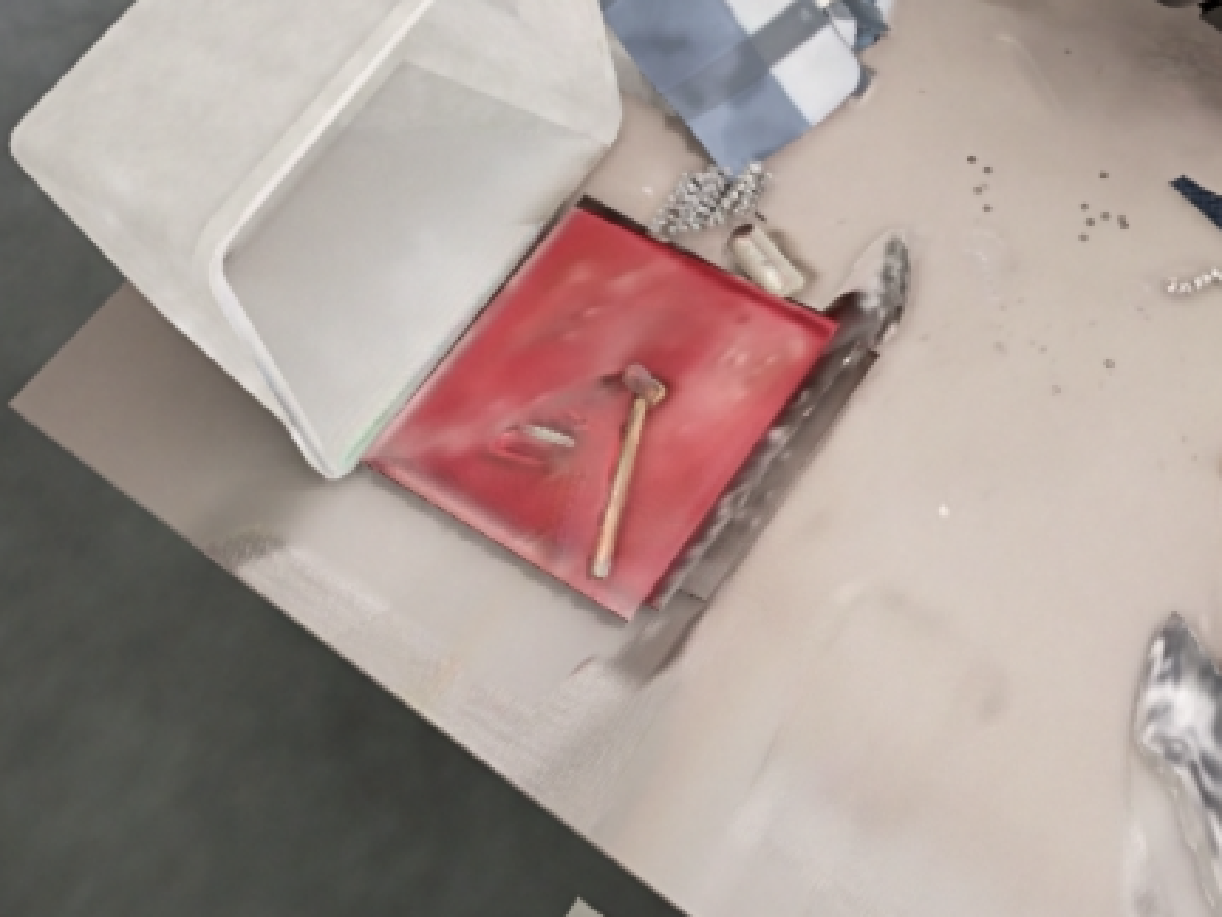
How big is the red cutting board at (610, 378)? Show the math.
Actual size ≈ 47.9 cm
Opposite edges: (495, 541), (695, 260)
Apparent size = √((695 - 495)² + (541 - 260)²) = 345 px
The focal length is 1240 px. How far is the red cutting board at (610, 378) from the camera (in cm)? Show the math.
Depth = focal length · actual size / apparent size = 1240 · 47.9 / 345 = 172.2 cm
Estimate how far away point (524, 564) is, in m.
1.60
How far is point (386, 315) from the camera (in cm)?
175.1
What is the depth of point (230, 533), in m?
1.64
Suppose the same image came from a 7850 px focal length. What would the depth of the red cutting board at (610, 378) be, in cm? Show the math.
Depth = focal length · actual size / apparent size = 7850 · 47.9 / 345 = 1089.9 cm
